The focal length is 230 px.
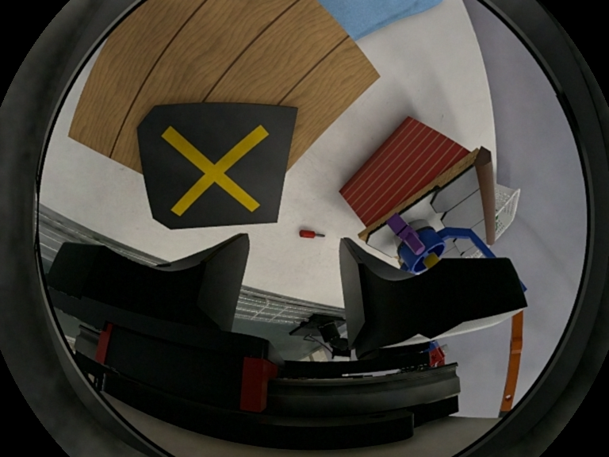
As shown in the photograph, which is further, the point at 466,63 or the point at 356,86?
the point at 466,63

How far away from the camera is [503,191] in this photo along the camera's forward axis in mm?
492

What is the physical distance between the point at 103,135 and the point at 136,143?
0.033 metres

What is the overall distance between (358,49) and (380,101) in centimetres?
16.1

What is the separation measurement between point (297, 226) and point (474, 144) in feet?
1.538

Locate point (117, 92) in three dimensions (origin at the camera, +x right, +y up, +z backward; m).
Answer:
(-0.139, 0.101, -0.105)

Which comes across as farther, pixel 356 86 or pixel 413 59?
pixel 413 59

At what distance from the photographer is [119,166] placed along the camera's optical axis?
0.723ft

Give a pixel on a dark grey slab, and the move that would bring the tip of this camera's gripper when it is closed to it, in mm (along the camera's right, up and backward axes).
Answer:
[230,167], offset (-55, 56, -36)

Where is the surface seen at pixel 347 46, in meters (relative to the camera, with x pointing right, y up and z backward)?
(0.035, 0.149, -0.140)

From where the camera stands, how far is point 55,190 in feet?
0.605

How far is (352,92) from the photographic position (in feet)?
0.563

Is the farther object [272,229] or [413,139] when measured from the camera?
[272,229]

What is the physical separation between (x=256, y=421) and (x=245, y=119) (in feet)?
0.589

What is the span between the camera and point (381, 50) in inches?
9.02

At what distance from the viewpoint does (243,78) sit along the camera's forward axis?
0.455 feet

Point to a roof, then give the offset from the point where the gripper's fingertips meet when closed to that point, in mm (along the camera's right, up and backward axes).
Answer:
(382,191), offset (122, 57, -168)

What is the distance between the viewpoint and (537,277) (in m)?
0.508

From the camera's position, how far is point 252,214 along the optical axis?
22.3 centimetres
